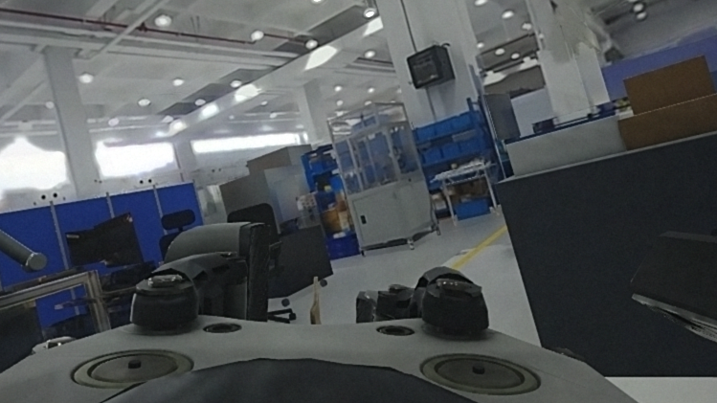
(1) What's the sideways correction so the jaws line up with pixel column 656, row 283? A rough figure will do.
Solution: Probably 14 centimetres right.
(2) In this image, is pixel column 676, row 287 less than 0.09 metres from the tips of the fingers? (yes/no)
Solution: no
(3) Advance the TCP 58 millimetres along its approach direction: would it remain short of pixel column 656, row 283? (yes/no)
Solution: no
